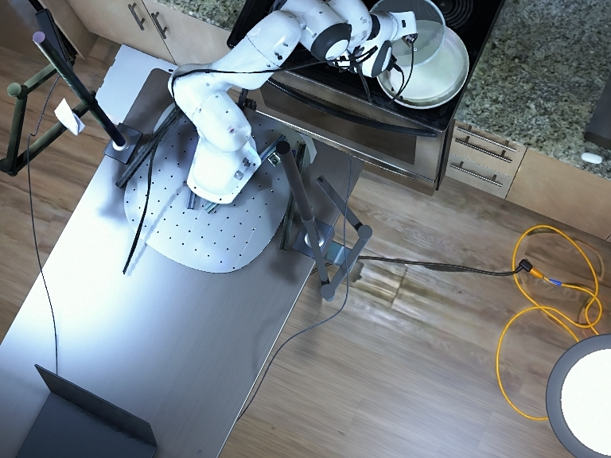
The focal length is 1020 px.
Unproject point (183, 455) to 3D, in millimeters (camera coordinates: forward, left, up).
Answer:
(2673, 321, -595)

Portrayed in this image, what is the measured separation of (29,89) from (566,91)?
1652 mm

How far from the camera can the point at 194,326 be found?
2747mm

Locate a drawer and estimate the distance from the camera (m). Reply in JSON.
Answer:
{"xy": [493, 182], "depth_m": 3.649}

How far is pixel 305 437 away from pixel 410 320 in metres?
0.602

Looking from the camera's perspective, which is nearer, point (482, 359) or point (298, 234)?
point (298, 234)

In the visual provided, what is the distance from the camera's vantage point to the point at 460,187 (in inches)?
158.41

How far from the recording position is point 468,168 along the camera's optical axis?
3726 mm

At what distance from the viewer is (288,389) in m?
3.901

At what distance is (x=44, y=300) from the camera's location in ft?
9.178

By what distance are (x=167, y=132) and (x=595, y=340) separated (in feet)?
5.580

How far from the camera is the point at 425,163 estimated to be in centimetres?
355.8

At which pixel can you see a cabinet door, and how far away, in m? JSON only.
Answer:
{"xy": [578, 198], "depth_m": 3.504}

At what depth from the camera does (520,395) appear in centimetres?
382.6

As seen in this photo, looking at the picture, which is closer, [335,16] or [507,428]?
[335,16]

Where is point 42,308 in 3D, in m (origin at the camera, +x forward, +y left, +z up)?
(2.793, 0.722, -0.219)

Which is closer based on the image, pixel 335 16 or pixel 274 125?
pixel 335 16

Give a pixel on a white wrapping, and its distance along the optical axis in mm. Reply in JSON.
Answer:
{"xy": [67, 115], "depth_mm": 2531}

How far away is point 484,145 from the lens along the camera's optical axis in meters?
3.416

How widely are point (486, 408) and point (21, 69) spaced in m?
2.356
